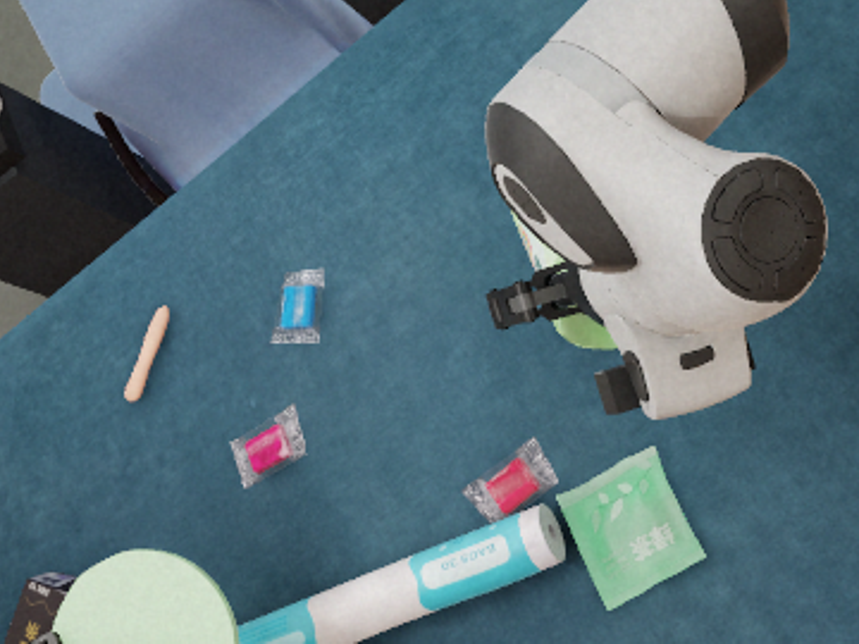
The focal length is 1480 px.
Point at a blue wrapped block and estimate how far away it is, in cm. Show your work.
Position in the image: (304, 318)
Opposite edges: (294, 343), (301, 271)
Size in pixels = √((301 - 294)² + (343 - 271)²) = 72 px
Physical size ≈ 6.4 cm
Distance = focal length × physical size / size in pixels = 1480 × 6.4 / 72 = 131.6 cm
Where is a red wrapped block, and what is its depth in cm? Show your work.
Position in the image: (497, 494)
Opposite edges: (478, 510), (546, 459)
Size in pixels = √((546 - 478)² + (510 - 459)²) = 85 px
Physical size ≈ 6.9 cm
Distance = focal length × physical size / size in pixels = 1480 × 6.9 / 85 = 120.1 cm
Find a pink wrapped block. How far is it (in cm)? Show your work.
Position in the image: (285, 447)
Opposite edges: (237, 465), (300, 429)
Size in pixels = √((300 - 237)² + (465 - 429)²) = 73 px
Physical size ≈ 6.6 cm
Distance = focal length × physical size / size in pixels = 1480 × 6.6 / 73 = 133.8 cm
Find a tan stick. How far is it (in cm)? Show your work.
Position in the image: (153, 330)
Opposite edges: (130, 400), (166, 305)
Size in pixels = √((166 - 130)² + (400 - 305)²) = 102 px
Physical size ≈ 9.1 cm
Distance = focal length × physical size / size in pixels = 1480 × 9.1 / 102 = 132.0 cm
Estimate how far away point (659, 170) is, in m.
0.710
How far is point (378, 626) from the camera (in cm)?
115.7
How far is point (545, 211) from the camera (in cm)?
74.1
